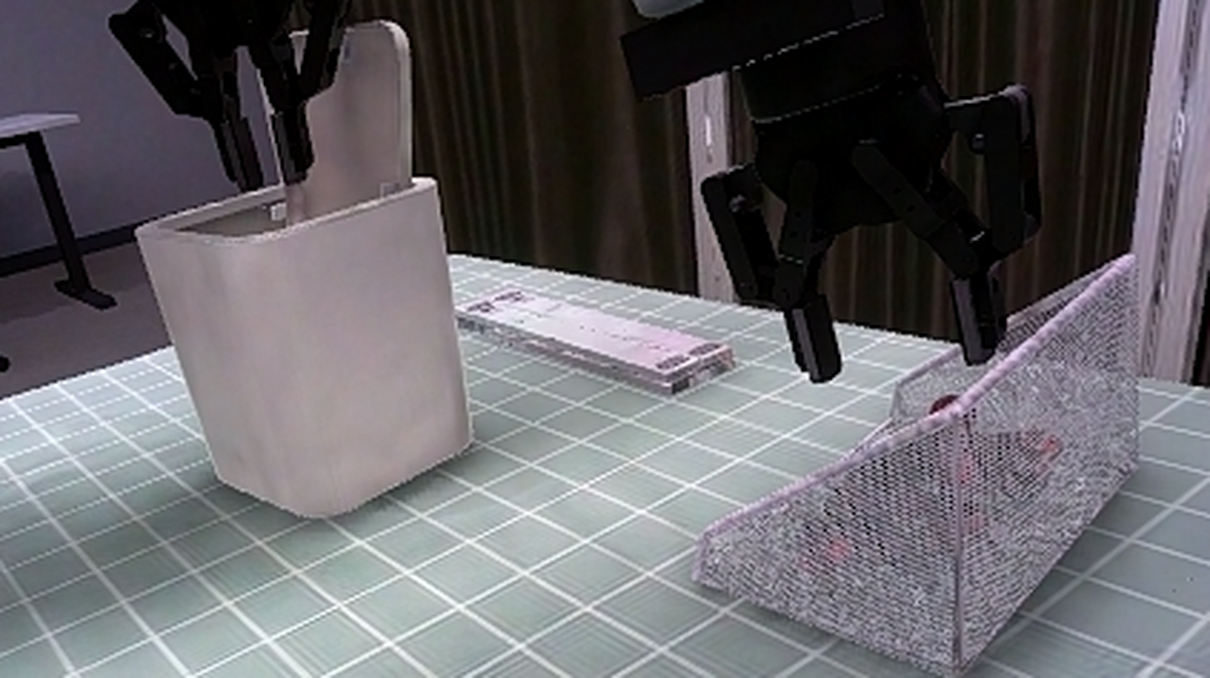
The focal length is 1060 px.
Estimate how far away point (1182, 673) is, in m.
0.38
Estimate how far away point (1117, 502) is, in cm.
49.4
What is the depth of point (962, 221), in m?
0.44
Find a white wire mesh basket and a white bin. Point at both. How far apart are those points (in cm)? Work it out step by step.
White wire mesh basket: pixel (1011, 361), depth ≈ 38.2 cm
White bin: pixel (290, 336), depth ≈ 55.2 cm
Gap in the image plane ≈ 29.8 cm
Depth gap = 55.2 - 38.2 = 17.0 cm
Total distance = sqrt(gap in the image plane^2 + depth gap^2) = sqrt(29.8^2 + 17.0^2) = 34.3 cm
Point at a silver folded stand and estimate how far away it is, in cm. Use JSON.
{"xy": [685, 367], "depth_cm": 69.3}
